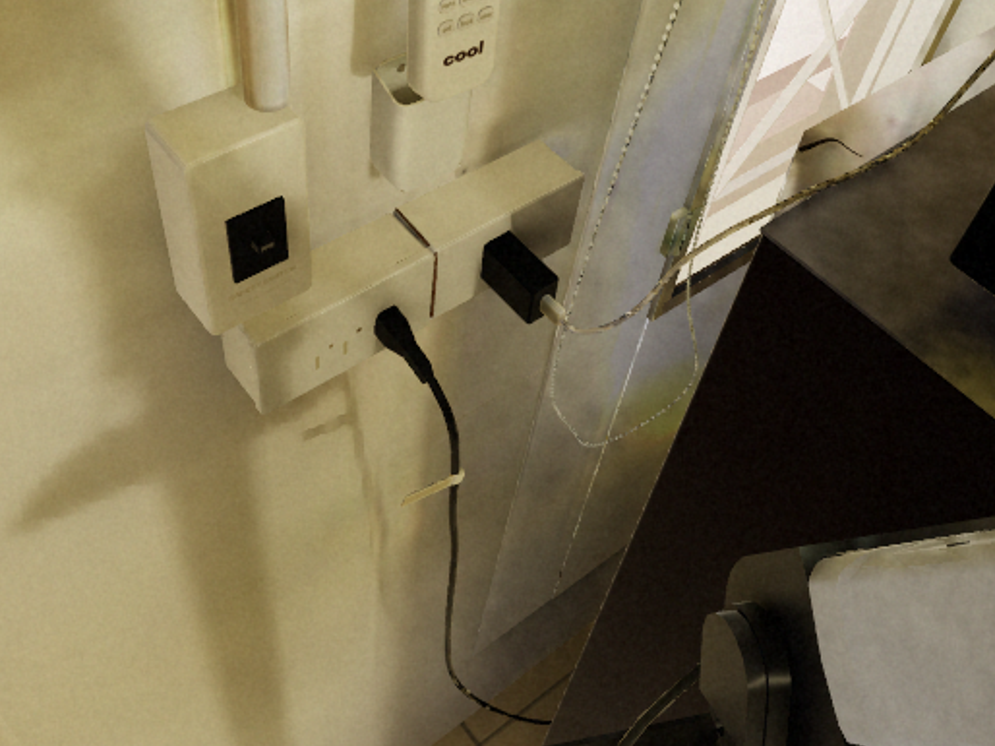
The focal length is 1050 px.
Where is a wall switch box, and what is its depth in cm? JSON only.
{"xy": [208, 175], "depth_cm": 47.5}
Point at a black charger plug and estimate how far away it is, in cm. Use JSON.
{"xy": [508, 262], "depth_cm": 65.0}
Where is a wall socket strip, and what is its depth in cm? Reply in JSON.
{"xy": [444, 262], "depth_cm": 64.3}
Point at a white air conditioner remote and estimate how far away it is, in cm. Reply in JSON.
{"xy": [448, 26], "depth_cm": 48.8}
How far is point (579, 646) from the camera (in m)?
1.794
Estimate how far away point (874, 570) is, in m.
0.273
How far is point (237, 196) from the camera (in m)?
0.497
